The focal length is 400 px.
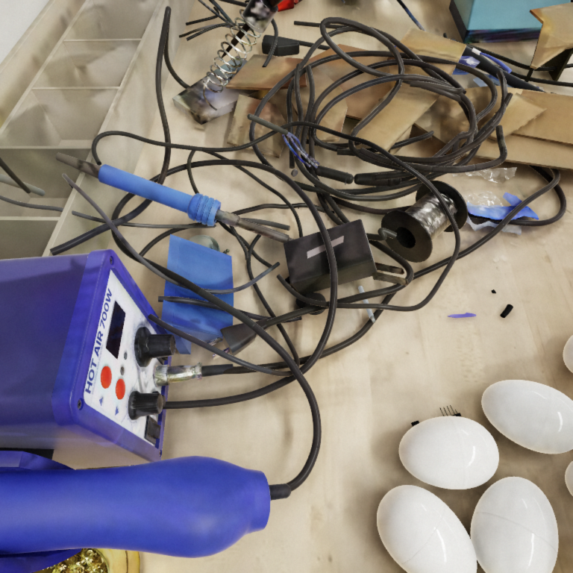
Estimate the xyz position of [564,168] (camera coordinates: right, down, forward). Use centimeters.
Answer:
(28.3, -12.0, 41.1)

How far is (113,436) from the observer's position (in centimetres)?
21.7

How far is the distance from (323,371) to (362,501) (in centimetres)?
9.6

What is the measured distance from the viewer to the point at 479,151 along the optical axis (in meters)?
0.428

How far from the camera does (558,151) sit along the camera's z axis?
419 mm

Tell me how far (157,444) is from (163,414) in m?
0.021

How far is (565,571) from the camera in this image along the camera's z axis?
0.829 feet

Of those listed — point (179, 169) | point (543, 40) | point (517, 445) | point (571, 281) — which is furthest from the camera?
point (543, 40)

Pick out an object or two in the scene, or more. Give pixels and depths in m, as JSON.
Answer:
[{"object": "blue hot air gun handle", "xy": [163, 523], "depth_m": 0.192}]

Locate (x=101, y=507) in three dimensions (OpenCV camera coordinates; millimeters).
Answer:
(-86, 103, 188)

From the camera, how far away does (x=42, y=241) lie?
0.359m

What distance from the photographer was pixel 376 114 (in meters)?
0.424

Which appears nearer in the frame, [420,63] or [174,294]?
[174,294]

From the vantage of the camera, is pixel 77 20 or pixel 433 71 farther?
pixel 77 20

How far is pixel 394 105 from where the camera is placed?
438mm

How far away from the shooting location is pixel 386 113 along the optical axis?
0.435m

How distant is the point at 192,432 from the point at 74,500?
12.4 cm

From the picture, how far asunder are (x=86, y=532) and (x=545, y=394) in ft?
0.918
